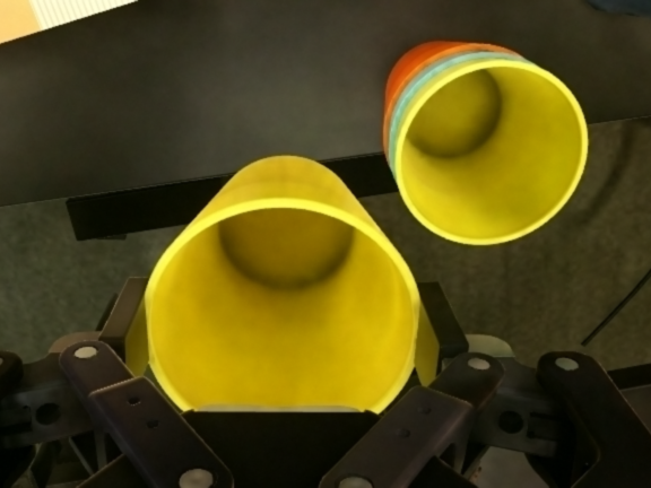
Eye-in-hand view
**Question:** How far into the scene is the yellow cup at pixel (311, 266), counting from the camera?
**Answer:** I'd estimate 282 millimeters.

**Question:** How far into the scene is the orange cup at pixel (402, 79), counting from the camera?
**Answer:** I'd estimate 327 millimeters.

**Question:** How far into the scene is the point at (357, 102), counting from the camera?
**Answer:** I'd estimate 411 millimeters.

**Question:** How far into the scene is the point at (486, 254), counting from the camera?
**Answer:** I'd estimate 1275 millimeters.

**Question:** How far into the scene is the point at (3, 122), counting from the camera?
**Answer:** I'd estimate 403 millimeters.

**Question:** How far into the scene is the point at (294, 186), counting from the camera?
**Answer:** I'd estimate 202 millimeters.

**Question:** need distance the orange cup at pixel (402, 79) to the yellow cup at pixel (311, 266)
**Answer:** Looks like 102 millimeters.

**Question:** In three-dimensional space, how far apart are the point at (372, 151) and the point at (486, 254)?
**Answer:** Just about 892 millimeters.

